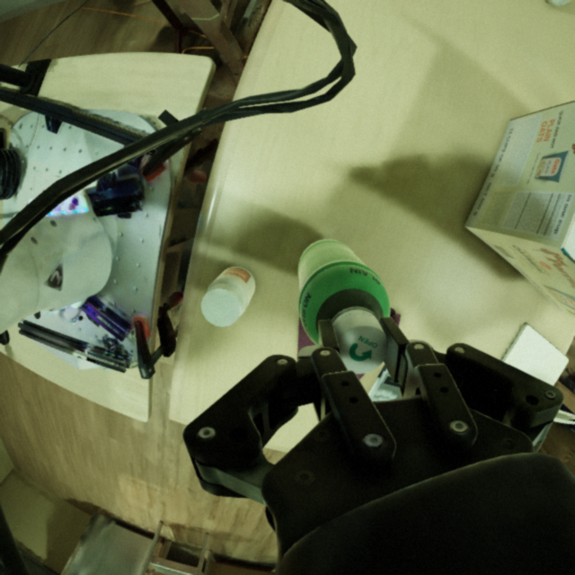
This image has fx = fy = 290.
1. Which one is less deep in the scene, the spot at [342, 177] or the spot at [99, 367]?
The spot at [342, 177]
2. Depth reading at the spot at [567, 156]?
18.1 centimeters
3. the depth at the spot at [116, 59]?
32.6 centimeters
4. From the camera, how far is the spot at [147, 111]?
35.7 centimeters
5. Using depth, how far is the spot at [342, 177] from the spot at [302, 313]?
22.4 centimeters
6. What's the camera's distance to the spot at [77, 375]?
50.2 centimeters
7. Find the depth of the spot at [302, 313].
19.8 centimeters
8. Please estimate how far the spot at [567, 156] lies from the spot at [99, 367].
79.3 centimeters
